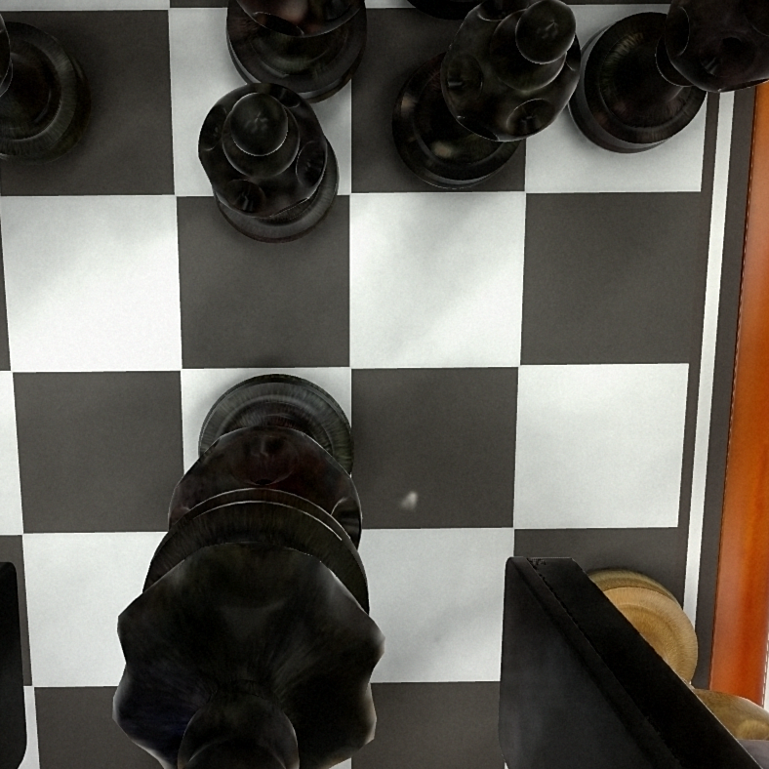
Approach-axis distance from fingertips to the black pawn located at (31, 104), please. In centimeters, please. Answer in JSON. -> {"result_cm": 8.2}
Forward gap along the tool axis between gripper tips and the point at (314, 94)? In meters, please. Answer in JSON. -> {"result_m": 0.089}
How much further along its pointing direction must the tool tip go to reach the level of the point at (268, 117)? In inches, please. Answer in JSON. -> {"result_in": 1.1}
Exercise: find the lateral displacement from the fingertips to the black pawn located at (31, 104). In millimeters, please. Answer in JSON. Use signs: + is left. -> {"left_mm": 49}
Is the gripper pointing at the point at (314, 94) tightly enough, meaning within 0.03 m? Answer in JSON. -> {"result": false}
